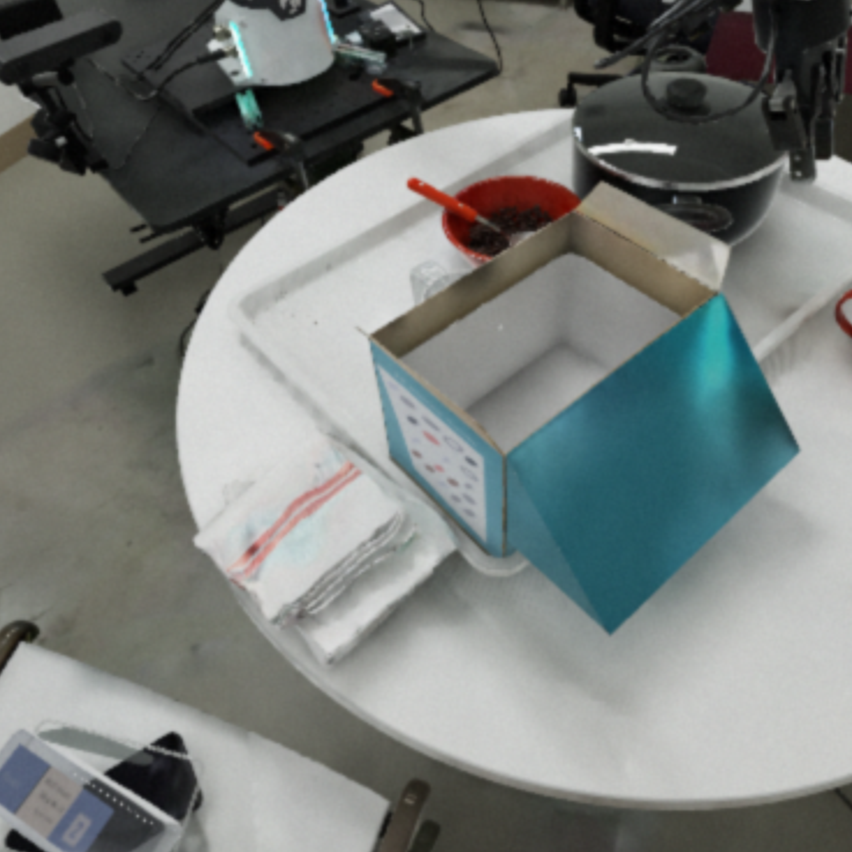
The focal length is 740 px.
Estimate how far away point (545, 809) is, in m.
1.158
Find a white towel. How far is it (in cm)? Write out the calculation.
Position in the image: (392, 540)
Endpoints: (255, 604), (392, 481)
Apparent span = √((392 − 255)² + (604 − 481)²) = 184 px
Physical span ≈ 14.8 cm
Distance from the camera = focal length × physical span ÷ apparent span = 740 × 14.8 ÷ 184 = 59.5 cm
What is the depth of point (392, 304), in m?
0.832
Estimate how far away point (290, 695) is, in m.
1.295
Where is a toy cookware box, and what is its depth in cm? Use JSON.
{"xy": [586, 461], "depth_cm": 51.2}
